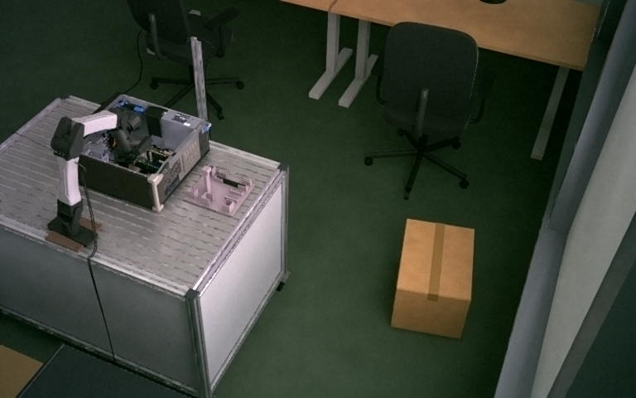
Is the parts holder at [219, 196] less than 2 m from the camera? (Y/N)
N
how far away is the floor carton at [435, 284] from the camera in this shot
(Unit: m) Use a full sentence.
From the lens, the floor carton at [435, 284] is about 3.19 m away.
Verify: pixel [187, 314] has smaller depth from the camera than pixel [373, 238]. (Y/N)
Y
